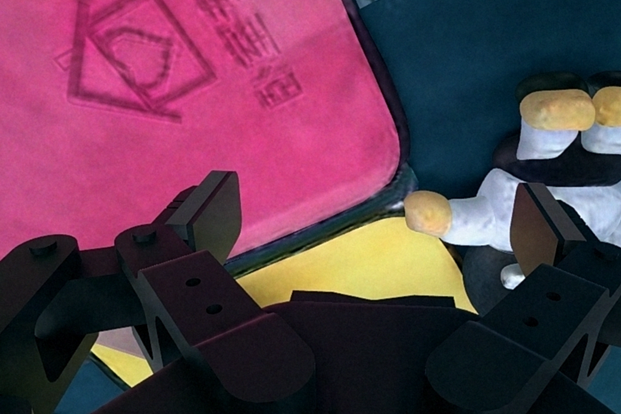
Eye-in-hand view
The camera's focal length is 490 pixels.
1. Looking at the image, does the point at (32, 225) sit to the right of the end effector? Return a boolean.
False
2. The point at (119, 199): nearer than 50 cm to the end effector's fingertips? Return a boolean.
True
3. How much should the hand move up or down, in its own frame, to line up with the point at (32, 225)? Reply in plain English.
The point at (32, 225) is 7.8 cm down.
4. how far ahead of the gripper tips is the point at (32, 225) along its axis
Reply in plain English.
12.1 cm in the pointing direction.
